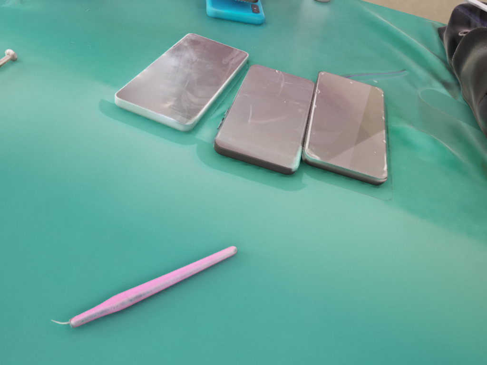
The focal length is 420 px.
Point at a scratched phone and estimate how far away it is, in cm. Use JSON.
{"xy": [260, 130], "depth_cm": 37.2}
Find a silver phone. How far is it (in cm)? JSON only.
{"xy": [181, 103], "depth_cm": 37.8}
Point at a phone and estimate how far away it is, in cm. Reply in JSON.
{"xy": [335, 140], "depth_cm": 38.3}
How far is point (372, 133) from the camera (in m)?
0.403
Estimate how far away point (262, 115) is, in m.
0.389
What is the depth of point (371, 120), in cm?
42.0
